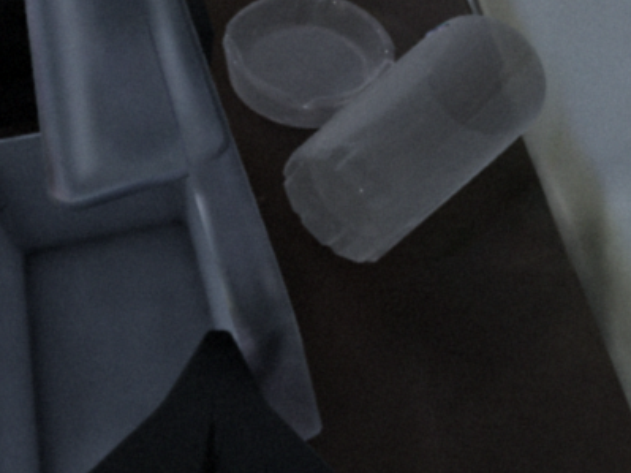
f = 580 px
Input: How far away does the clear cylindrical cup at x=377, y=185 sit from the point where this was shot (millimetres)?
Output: About 237 millimetres.
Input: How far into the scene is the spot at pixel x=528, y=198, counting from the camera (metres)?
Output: About 0.325 metres.
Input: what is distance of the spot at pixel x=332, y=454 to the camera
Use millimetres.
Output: About 236 millimetres.
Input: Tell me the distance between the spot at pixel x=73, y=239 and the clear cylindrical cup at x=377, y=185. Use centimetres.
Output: About 14.4 centimetres.
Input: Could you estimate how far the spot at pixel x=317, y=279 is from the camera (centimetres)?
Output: About 27.9 centimetres.
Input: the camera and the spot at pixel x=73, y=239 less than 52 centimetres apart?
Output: Yes.
